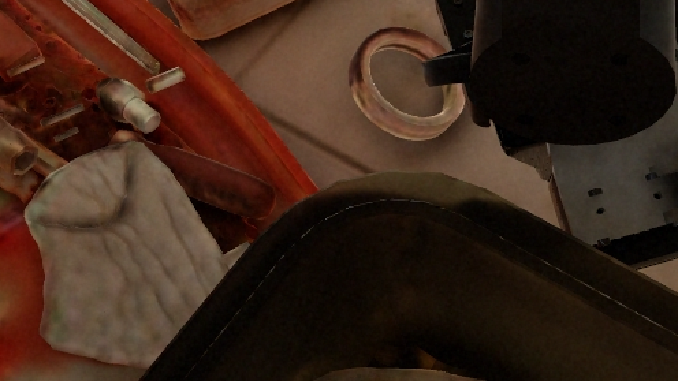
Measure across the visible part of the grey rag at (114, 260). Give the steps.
True size ≈ 7.4 cm
Edges: (43, 305), (196, 210)
Size in pixels = √((196 − 43)² + (305 − 210)²) = 180 px
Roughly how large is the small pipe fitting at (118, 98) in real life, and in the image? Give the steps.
True size ≈ 3.6 cm
Edges: (98, 83), (157, 127)
Size in pixels = √((157 − 98)² + (127 − 83)²) = 74 px
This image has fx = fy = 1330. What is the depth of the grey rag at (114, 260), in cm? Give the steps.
Depth = focal length × true size ÷ size in pixels = 1330 × 7.4 ÷ 180 = 54.7 cm
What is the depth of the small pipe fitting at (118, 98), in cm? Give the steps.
Depth = focal length × true size ÷ size in pixels = 1330 × 3.6 ÷ 74 = 64.7 cm
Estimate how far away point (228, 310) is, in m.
0.38
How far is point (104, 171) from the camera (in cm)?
59.4
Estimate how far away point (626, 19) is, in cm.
34.0
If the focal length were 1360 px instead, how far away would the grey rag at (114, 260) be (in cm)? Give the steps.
Depth = focal length × true size ÷ size in pixels = 1360 × 7.4 ÷ 180 = 55.9 cm
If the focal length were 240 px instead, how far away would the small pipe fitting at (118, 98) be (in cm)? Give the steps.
Depth = focal length × true size ÷ size in pixels = 240 × 3.6 ÷ 74 = 11.7 cm
